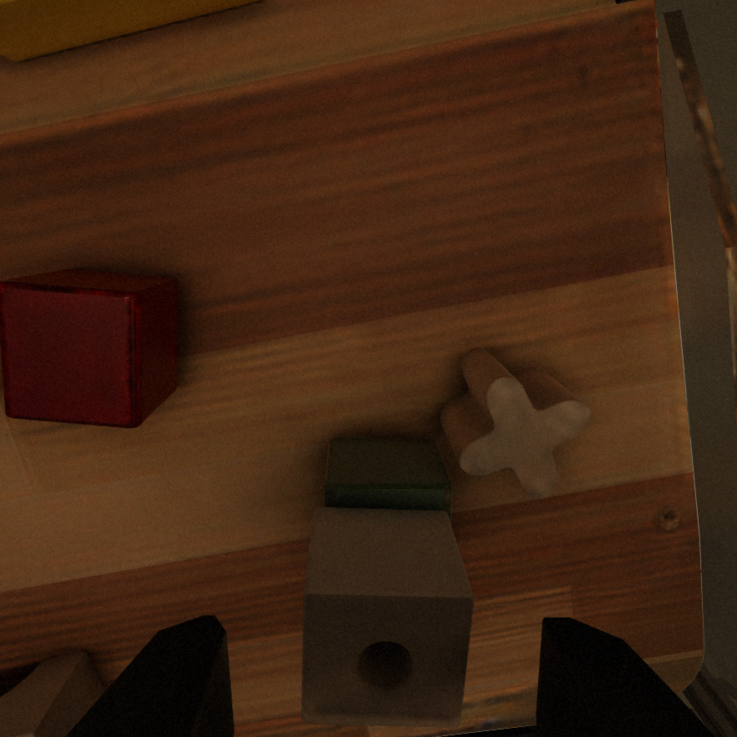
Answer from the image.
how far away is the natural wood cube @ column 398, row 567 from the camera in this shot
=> 104 millimetres.
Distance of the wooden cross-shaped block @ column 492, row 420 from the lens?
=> 121 millimetres.
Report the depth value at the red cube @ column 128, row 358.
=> 113 millimetres.
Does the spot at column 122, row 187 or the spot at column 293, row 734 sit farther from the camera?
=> The spot at column 293, row 734.
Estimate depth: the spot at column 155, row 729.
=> 67 millimetres.
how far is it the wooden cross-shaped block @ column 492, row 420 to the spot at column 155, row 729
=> 83 millimetres.
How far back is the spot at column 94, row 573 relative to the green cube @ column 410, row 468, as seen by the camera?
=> 28 millimetres.
